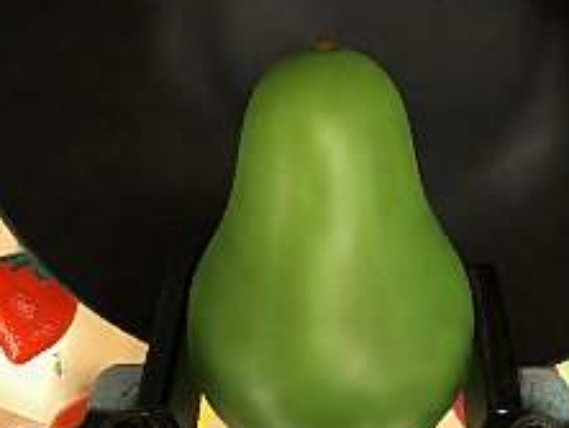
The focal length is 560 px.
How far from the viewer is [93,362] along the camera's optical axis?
344mm

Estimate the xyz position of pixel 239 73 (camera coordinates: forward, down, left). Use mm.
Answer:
(157, -41, 13)

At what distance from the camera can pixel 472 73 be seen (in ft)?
0.484

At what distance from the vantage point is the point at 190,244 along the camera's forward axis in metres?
0.172

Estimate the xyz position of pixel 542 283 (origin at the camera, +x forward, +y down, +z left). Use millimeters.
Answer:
(156, 22, -78)

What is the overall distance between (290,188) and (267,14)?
6.9cm

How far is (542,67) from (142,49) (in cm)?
11.1

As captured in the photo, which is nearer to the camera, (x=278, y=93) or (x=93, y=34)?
(x=278, y=93)

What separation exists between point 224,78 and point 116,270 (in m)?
0.063

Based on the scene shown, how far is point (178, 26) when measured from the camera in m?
0.143

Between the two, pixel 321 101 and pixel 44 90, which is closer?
pixel 321 101

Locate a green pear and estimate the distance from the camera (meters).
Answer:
(349, 280), 0.094 meters

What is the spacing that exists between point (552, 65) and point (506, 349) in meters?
0.084

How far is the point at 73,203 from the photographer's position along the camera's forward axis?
0.457 ft

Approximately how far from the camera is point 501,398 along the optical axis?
9.6cm

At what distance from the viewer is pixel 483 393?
0.098 m

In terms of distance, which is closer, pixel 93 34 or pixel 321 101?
pixel 321 101

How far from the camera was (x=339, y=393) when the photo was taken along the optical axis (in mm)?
94
